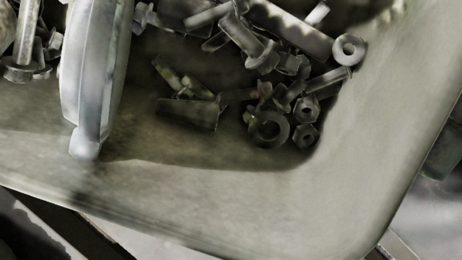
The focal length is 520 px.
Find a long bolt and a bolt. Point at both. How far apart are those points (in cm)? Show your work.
Long bolt: pixel (29, 11), depth ≈ 16.1 cm
Bolt: pixel (230, 24), depth ≈ 15.6 cm
Difference in the image plane ≈ 6.2 cm
Depth difference = 16.1 - 15.6 = 0.5 cm
Distance = sqrt(difference in the image plane^2 + depth difference^2) = sqrt(6.2^2 + 0.5^2) = 6.2 cm
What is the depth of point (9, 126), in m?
0.157
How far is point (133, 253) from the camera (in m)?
0.224
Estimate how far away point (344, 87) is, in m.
0.174
